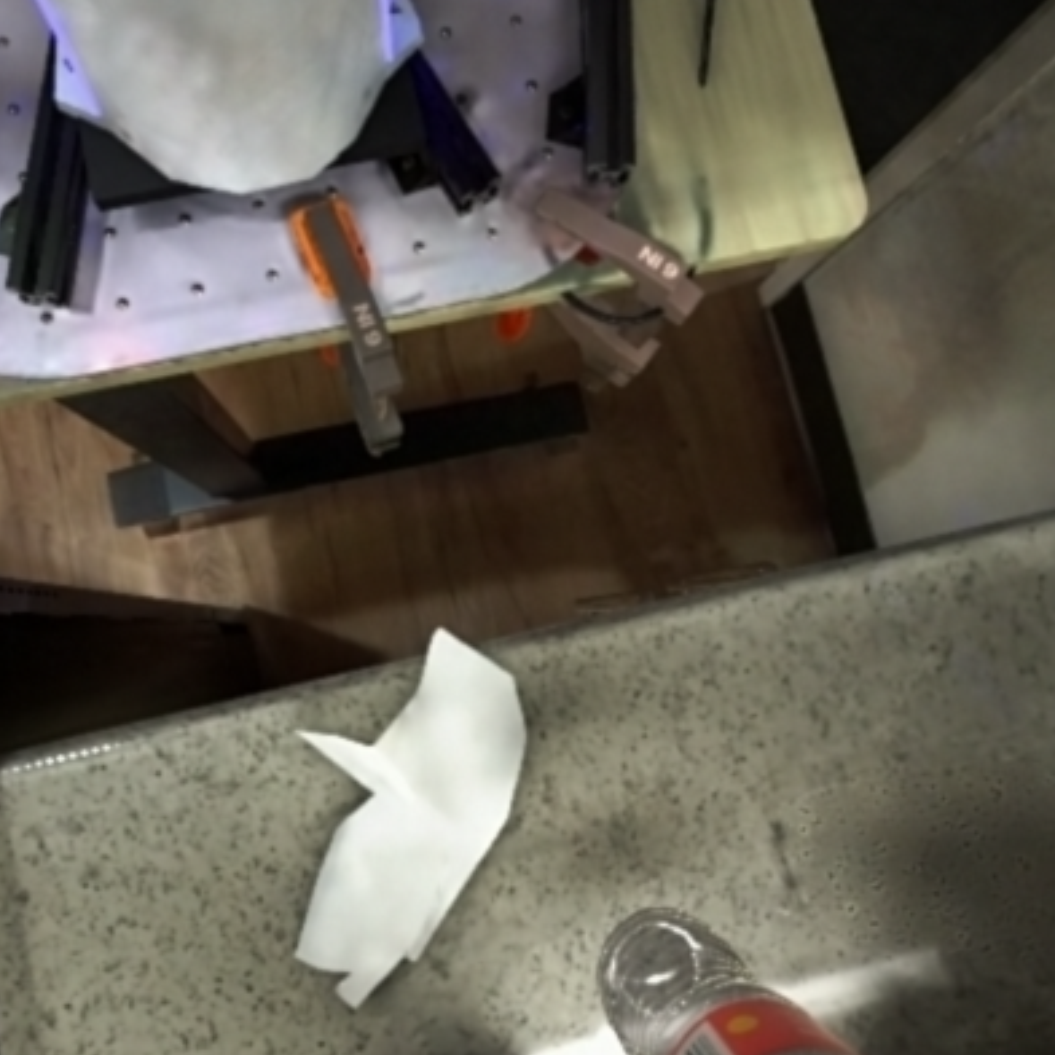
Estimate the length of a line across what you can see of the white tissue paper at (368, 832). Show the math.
True span ≈ 14.7 cm
Edge pixels: (298, 942), (481, 655)
Span in pixels = √((481 - 298)² + (942 - 655)²) = 340 px
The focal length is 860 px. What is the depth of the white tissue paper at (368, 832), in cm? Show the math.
Distance = focal length · true span / span in pixels = 860 · 14.7 / 340 = 37.2 cm
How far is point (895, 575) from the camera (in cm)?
40.9
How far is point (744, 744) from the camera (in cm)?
39.5
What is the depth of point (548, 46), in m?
0.48
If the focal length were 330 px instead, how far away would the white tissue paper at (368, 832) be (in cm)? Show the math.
Distance = focal length · true span / span in pixels = 330 · 14.7 / 340 = 14.3 cm
